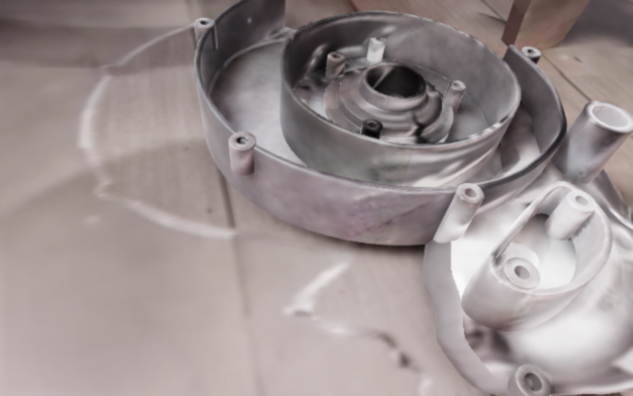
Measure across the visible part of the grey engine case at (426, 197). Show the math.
Physical span ≈ 25.6 cm
Opposite edges: (245, 197), (622, 197)
Span in the image = 622 - 245 = 377 px
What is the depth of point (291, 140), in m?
0.293
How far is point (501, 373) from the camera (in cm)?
20.5
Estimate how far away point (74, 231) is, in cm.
26.4
